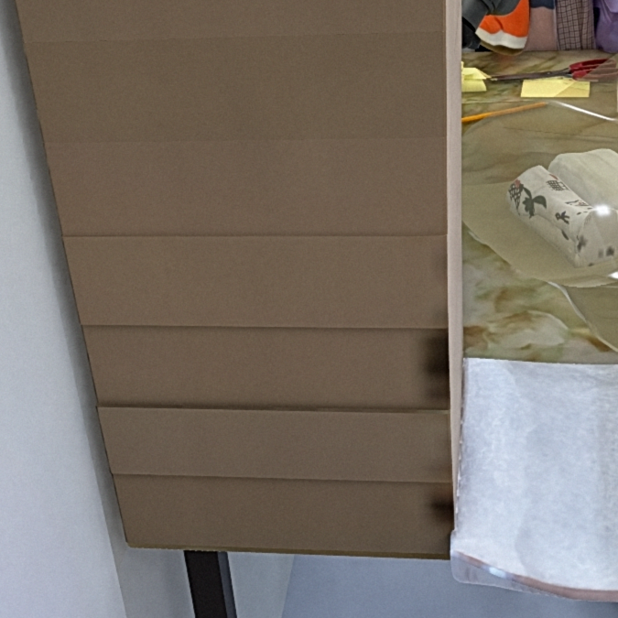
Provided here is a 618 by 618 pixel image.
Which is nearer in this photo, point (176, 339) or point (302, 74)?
point (302, 74)

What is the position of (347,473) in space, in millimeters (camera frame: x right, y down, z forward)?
(34, 147, 1152)

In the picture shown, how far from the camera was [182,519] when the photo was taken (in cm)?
121.3

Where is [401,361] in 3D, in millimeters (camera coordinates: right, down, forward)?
(77, 44, 1084)

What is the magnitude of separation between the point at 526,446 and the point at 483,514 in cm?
11.6

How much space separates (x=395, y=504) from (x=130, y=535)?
0.853ft

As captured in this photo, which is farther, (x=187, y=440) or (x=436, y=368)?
(x=187, y=440)

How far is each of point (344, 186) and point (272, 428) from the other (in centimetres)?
24.8

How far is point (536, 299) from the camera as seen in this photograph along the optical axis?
1548 millimetres

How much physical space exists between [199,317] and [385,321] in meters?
0.156

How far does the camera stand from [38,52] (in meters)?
0.973

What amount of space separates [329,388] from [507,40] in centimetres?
118.9

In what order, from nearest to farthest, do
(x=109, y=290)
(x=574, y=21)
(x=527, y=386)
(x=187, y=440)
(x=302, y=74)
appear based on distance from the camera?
(x=302, y=74) < (x=109, y=290) < (x=187, y=440) < (x=527, y=386) < (x=574, y=21)

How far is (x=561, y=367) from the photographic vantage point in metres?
1.410

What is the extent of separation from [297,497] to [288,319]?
7.72 inches

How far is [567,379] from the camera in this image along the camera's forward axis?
1390mm

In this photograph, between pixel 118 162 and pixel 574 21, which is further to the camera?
pixel 574 21

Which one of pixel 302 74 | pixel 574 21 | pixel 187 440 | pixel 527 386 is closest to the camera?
pixel 302 74

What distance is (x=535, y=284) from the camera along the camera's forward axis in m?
1.578

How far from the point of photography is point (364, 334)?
1.074 metres

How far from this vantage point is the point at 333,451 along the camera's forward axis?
1.140 meters

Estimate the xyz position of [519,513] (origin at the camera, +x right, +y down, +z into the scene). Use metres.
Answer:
(0.198, 0.192, 1.212)

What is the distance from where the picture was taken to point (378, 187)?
998 millimetres
